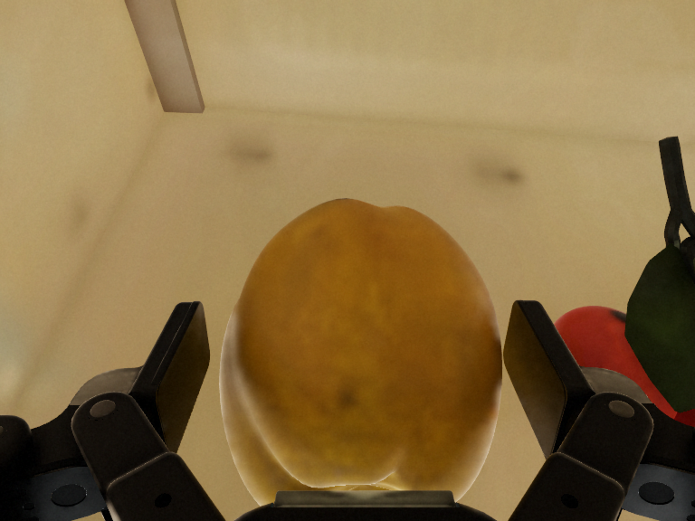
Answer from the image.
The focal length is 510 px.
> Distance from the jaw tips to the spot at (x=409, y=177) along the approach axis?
9.9 cm or so.
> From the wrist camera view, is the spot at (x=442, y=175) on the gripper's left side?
nope
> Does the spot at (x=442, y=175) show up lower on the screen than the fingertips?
Nope.
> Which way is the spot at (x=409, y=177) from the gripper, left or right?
The answer is right.
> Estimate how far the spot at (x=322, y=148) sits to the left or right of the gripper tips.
Best guess: 1.5 cm left.
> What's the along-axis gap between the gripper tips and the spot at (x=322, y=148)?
Around 11.7 cm to go.
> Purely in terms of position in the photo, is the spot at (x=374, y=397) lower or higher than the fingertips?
In the photo, the spot at (x=374, y=397) appears lower than the fingertips.
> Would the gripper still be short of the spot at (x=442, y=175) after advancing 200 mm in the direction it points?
nope
